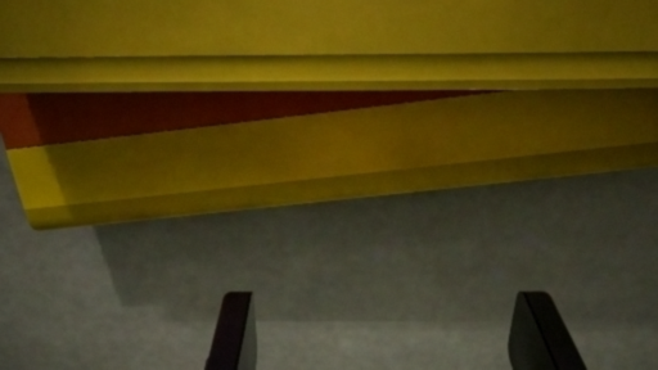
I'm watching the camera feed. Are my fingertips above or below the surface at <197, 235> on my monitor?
Below
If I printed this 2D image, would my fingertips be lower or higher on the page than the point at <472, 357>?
Higher
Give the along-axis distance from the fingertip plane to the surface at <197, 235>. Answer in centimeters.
10.1cm
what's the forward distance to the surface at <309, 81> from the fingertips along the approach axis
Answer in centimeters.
2.7cm
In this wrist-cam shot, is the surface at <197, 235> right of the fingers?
No
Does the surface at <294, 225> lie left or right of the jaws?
Left
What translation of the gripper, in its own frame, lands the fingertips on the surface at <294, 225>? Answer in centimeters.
Left: 2.9cm, down: 3.8cm, forward: 10.0cm
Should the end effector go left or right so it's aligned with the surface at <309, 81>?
Left
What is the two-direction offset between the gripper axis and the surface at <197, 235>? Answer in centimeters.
Left: 7.3cm, down: 4.4cm
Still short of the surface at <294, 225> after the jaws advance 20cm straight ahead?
No
